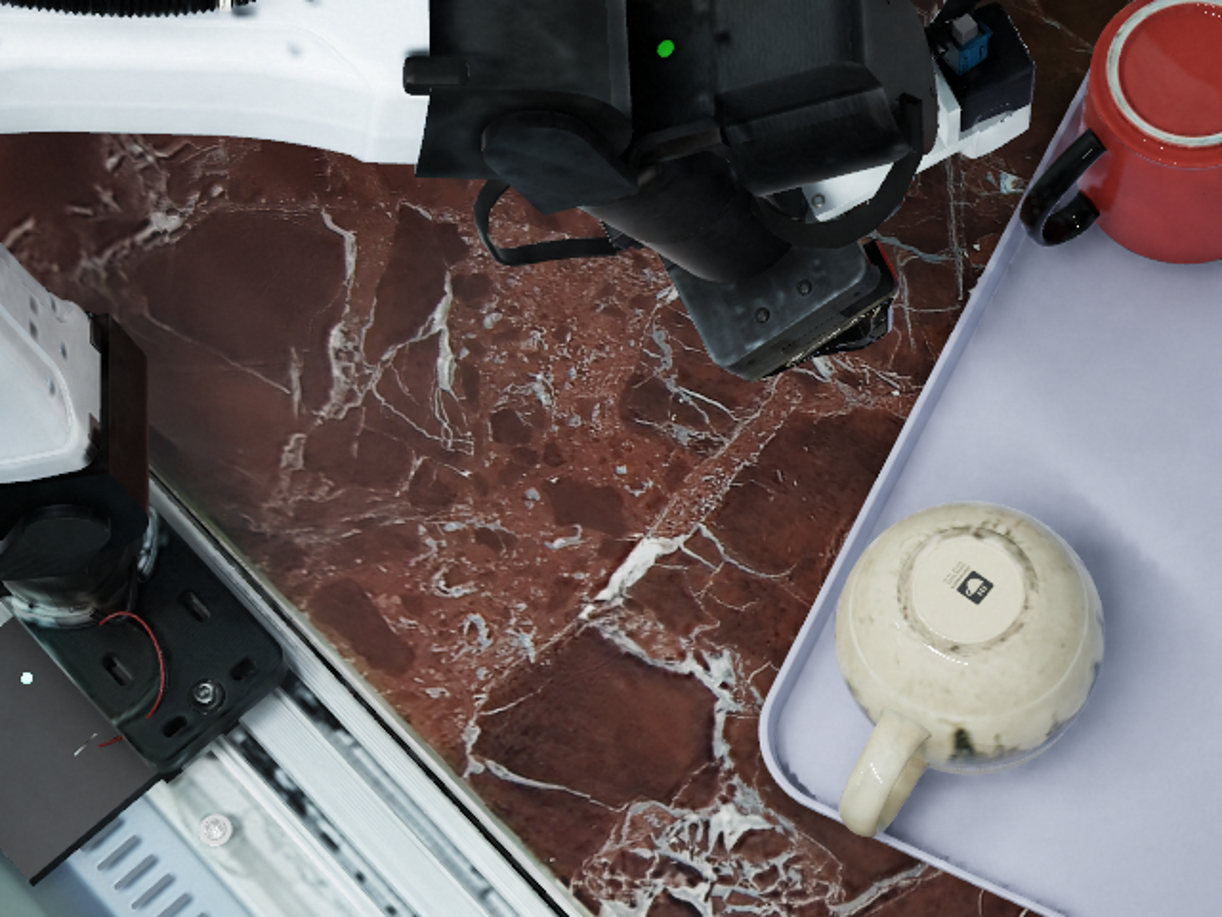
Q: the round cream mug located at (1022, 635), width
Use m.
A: 0.10
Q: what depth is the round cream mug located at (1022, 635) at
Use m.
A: 1.50
